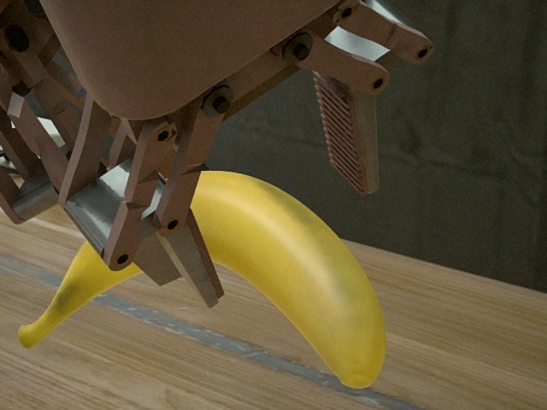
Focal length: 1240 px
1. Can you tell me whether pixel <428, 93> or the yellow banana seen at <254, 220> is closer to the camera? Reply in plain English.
The yellow banana seen at <254, 220>, I think.
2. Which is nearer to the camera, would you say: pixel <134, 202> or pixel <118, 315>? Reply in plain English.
The closer one is pixel <134, 202>.
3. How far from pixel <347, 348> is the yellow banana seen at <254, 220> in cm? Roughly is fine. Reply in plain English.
The distance is about 7 centimeters.
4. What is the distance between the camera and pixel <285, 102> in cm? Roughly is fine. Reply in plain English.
Approximately 114 centimeters.
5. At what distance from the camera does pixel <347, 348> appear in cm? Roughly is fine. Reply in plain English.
I'd estimate 41 centimeters.
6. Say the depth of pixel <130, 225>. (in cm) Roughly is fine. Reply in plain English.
That's 37 centimeters.
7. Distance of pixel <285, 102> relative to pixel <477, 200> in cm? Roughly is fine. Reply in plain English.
Roughly 22 centimeters in a straight line.
